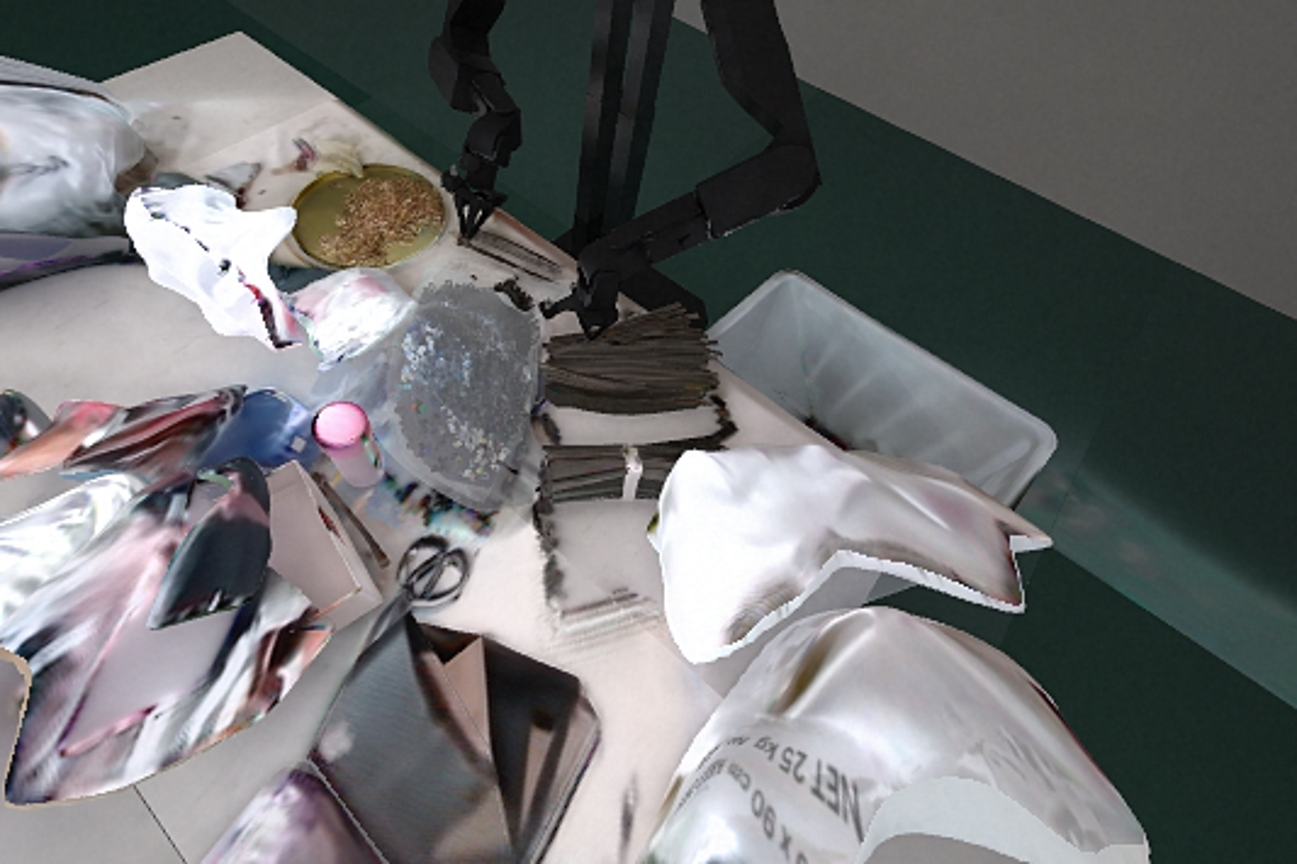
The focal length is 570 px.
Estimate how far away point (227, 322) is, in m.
0.977
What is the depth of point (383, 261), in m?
1.214
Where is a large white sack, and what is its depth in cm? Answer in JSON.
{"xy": [804, 502], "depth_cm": 82.6}
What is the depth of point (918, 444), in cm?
136.0
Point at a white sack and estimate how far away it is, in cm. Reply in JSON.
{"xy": [865, 707], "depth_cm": 62.6}
